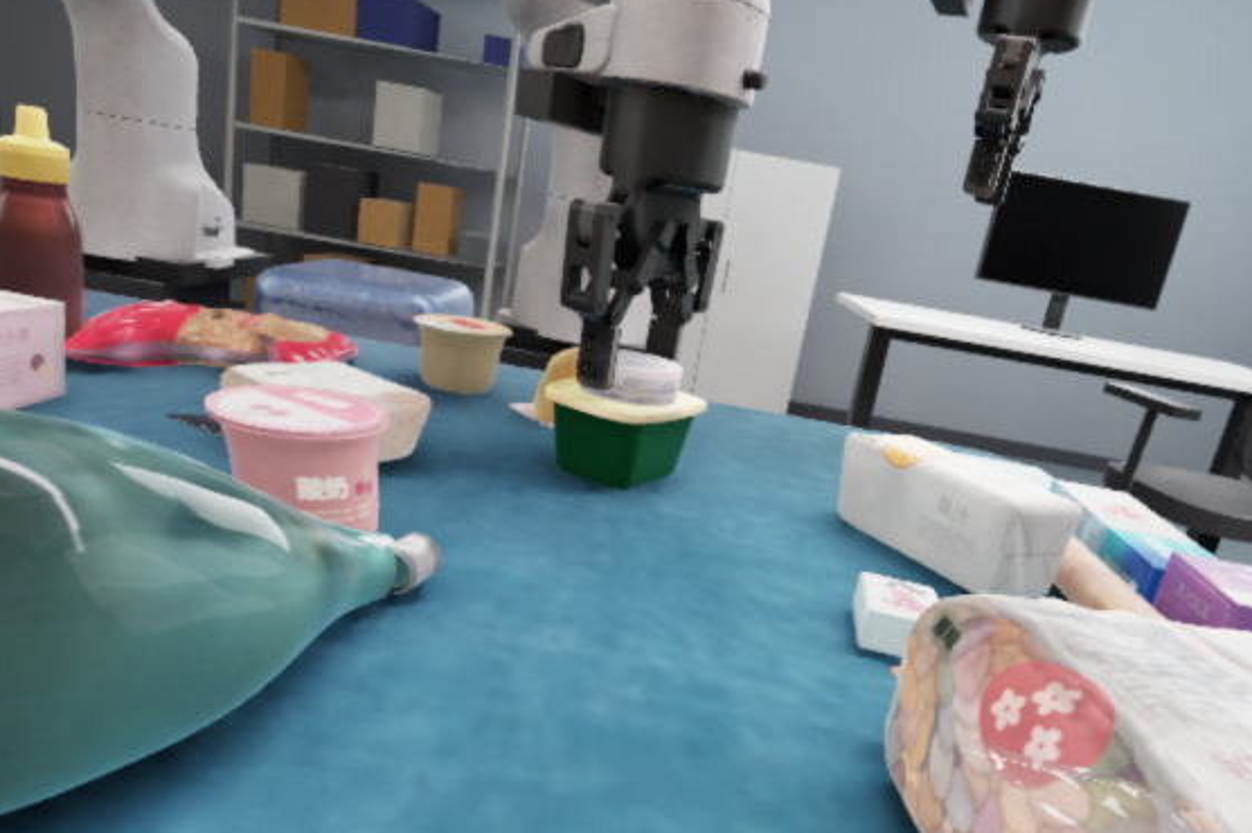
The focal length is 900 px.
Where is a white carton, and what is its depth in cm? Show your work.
Location: (987, 512)
Edges: (842, 473), (1060, 562)
Span in the image = sqrt((1060 - 842)^2 + (562 - 473)^2) = 235 px
Actual span ≈ 13.2 cm
Distance from the camera = focal length * actual span / span in the image = 900 * 13.2 / 235 = 50.6 cm
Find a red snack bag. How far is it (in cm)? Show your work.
Location: (208, 334)
Edges: (79, 331), (346, 337)
Span in the image = sqrt((346 - 79)^2 + (337 - 331)^2) = 267 px
Actual span ≈ 19.3 cm
Distance from the camera = focal length * actual span / span in the image = 900 * 19.3 / 267 = 65.1 cm
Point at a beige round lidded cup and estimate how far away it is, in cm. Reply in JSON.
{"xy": [451, 341], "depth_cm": 68.5}
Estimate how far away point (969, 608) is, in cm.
27.2
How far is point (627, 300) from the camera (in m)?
0.513
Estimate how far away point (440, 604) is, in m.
0.365
